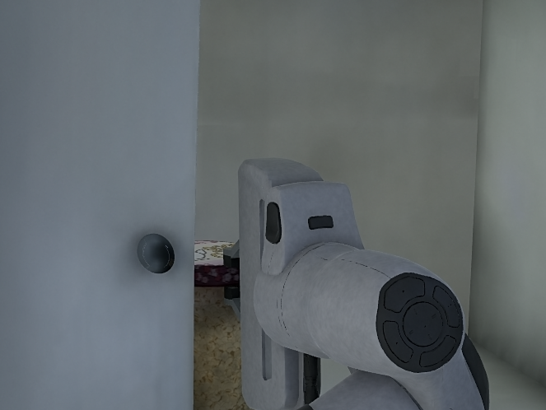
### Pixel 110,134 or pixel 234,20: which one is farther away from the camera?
pixel 234,20

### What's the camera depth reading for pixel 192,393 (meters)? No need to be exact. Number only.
1.7

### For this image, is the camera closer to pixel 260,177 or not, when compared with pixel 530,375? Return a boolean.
True

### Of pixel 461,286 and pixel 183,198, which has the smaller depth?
pixel 183,198

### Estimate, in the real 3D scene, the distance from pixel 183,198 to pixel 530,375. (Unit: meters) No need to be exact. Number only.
0.5

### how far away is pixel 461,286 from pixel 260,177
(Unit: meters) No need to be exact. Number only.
0.5

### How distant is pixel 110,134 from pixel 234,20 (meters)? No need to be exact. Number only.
0.4

